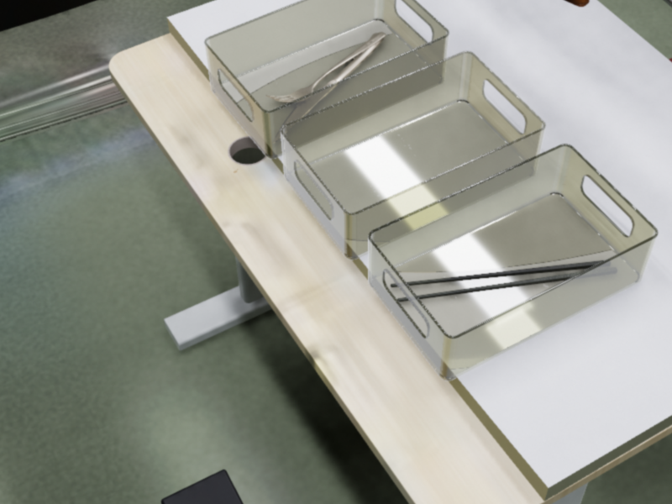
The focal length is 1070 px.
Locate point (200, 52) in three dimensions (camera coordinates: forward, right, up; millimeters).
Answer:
(1382, -174, 256)

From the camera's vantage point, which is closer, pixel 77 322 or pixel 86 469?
pixel 86 469

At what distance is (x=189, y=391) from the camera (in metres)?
1.79

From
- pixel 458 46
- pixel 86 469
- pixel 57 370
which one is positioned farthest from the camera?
pixel 57 370

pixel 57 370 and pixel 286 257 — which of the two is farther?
pixel 57 370

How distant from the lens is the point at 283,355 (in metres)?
1.84

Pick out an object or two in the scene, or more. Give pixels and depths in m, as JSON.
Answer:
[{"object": "black chopstick", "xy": [572, 266], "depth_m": 1.142}, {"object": "smoky plastic basket", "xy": [548, 193], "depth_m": 1.213}]

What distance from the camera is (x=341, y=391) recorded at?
1079mm

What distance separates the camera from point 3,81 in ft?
7.42

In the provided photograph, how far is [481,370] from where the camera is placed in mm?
1066

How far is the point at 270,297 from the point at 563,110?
0.44 metres

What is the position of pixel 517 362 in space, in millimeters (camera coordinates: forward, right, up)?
(1071, 182, -111)

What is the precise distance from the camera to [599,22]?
4.628 feet

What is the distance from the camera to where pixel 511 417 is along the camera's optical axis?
3.378 ft

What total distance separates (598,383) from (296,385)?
0.82 metres

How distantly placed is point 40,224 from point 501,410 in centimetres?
122.9

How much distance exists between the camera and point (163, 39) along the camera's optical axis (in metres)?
1.43

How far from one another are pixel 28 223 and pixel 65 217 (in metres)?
0.07
